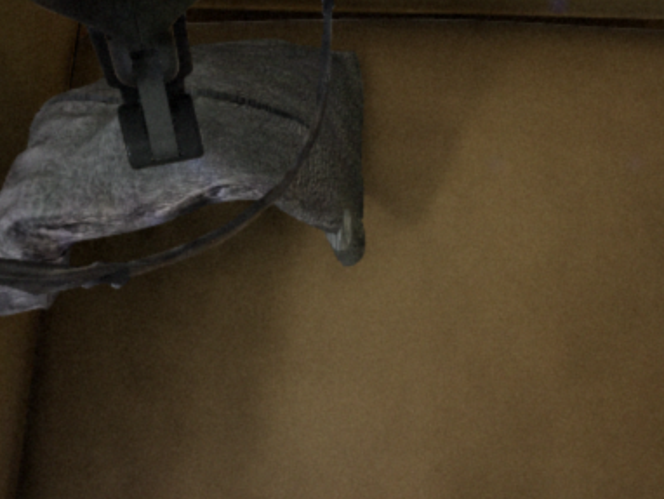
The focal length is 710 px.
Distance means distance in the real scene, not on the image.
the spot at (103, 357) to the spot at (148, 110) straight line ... 31 cm
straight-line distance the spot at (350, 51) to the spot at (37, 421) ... 38 cm
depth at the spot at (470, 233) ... 54 cm
